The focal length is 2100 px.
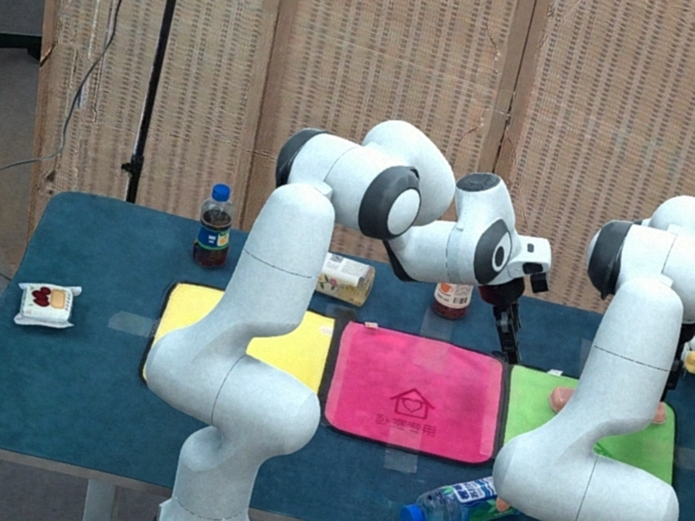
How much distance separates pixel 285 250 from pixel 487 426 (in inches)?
31.37

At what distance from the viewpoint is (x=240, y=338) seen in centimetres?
284.1

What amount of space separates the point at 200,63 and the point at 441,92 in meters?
0.52

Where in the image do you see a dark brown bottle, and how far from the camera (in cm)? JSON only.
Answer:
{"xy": [448, 300], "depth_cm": 367.2}

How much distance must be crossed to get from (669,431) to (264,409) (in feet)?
3.23

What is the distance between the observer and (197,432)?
2.96 meters

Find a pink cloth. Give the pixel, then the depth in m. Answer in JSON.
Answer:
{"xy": [437, 387], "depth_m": 3.526}

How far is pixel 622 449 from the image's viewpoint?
11.447 ft

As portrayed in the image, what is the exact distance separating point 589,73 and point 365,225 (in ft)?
4.24

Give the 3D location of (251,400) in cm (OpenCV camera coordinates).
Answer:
(-12.9, 18.8, 282.3)

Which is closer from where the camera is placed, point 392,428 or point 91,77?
point 392,428

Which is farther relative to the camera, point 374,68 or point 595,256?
point 374,68

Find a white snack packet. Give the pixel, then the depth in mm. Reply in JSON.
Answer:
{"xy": [59, 301], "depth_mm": 3484}

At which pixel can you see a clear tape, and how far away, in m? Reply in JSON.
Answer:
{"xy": [126, 323], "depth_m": 3.518}

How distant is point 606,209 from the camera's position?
13.572 feet

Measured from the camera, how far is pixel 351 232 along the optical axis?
4411 mm

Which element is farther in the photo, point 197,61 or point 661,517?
point 197,61

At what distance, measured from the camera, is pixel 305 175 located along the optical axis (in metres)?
2.87

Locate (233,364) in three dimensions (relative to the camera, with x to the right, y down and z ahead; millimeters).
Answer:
(-154, 142, 2849)

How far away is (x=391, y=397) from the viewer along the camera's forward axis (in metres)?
3.48

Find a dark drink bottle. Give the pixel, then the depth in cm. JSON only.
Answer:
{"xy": [212, 236], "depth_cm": 364.3}

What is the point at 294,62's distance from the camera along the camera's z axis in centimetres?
423.6
